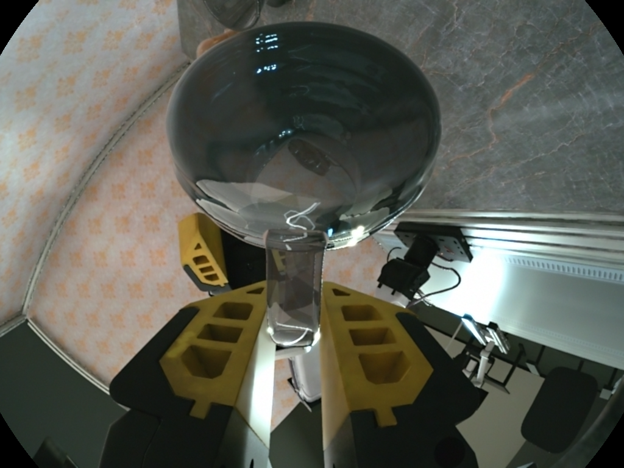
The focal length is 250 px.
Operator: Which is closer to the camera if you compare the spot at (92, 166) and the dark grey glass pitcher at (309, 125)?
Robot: the dark grey glass pitcher at (309, 125)
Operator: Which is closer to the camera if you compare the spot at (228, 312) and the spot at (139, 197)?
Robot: the spot at (228, 312)
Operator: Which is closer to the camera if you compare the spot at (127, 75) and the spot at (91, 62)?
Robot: the spot at (91, 62)
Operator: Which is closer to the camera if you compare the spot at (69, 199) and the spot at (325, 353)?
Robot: the spot at (325, 353)
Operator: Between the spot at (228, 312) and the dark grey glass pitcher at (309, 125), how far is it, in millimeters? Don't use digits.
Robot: sixty millimetres
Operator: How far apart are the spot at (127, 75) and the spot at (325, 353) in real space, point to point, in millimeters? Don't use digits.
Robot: six hundred seventy-six millimetres
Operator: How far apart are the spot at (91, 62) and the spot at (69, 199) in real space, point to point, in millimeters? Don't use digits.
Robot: four hundred eight millimetres
